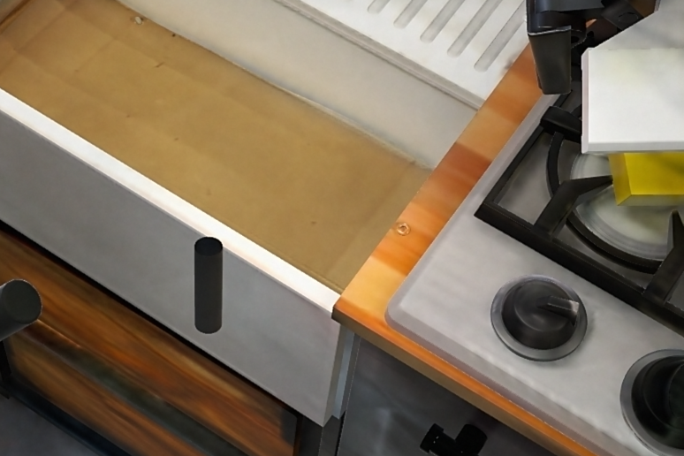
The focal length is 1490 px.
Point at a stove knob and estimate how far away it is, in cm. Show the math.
Position in the image: (540, 314)
Opposite edges: (511, 288), (567, 341)
Size in pixels = √((567 − 511)² + (341 − 288)²) = 77 px
Physical size ≈ 3.9 cm
Distance = focal length × physical size ÷ size in pixels = 1490 × 3.9 ÷ 77 = 75.5 cm
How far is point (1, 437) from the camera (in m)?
1.354
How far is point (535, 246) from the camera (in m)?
0.782
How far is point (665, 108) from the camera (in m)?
0.522
